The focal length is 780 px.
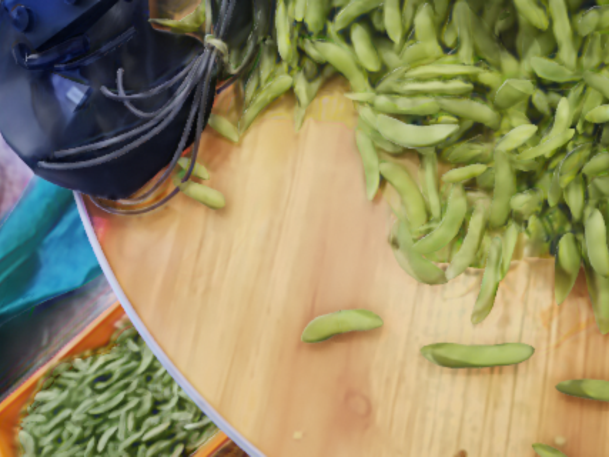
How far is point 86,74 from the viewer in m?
0.64

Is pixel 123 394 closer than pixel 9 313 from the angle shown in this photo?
Yes

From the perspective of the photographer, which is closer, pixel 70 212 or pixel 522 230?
pixel 522 230

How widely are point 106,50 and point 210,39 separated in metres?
0.10

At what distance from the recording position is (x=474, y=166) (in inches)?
18.29

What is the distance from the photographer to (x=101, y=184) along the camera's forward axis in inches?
23.54

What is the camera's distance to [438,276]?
0.47 meters

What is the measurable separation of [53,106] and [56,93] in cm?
1.9

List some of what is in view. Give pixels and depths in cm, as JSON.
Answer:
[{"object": "green edamame pod", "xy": [491, 359], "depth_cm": 43.5}, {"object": "black headgear", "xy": [133, 117], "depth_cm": 59.0}]

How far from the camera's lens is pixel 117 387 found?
3.974 feet

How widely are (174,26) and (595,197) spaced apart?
35.9 cm

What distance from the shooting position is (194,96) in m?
0.57

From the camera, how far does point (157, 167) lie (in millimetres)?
593

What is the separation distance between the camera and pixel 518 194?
1.475 ft

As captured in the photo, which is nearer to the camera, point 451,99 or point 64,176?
point 451,99

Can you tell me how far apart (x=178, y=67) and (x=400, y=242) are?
23.9cm

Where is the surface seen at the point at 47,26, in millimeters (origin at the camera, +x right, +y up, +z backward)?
(-205, 161, -623)

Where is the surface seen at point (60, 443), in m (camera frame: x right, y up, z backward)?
(-0.376, -0.331, -1.205)
